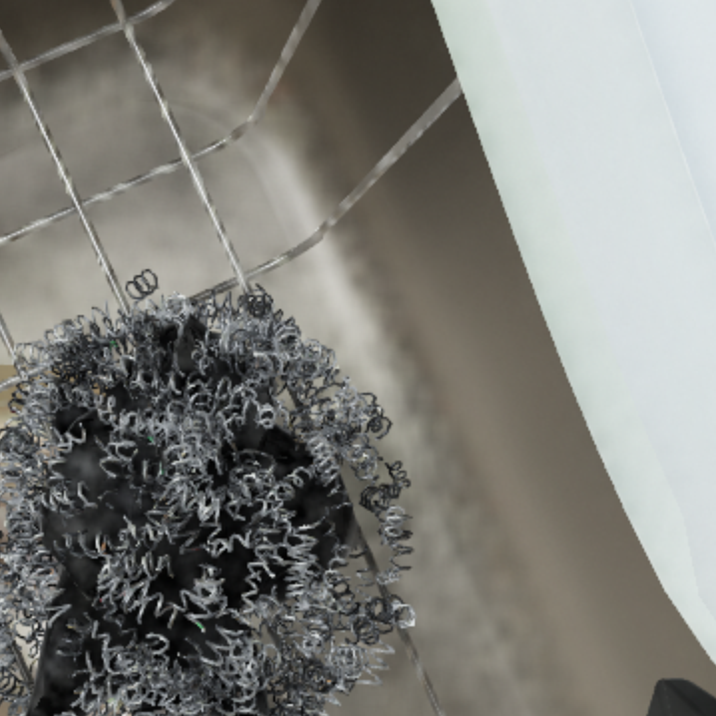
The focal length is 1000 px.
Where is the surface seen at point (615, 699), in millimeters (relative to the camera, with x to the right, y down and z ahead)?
(61, 81, 241)

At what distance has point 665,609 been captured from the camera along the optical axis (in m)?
0.20

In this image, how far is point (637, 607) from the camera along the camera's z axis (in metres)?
0.21

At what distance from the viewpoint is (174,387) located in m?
0.17

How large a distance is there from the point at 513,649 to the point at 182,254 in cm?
13.3

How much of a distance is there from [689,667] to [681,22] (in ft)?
0.48

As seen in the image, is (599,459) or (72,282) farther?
(72,282)

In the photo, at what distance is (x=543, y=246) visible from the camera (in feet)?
0.25

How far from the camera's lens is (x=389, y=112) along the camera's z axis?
0.22 m

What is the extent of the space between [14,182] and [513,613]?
16.8 centimetres

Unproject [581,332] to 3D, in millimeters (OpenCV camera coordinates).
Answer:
(16, -2, 76)

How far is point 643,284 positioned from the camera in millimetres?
76

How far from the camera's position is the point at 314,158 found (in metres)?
0.26

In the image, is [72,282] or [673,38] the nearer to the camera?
[673,38]

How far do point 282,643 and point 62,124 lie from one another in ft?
0.47

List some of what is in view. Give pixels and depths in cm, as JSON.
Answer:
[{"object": "gray steel wool scrubber", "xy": [144, 543], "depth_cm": 15.9}]

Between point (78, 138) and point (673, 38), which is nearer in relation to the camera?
point (673, 38)

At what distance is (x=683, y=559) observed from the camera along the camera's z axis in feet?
0.25
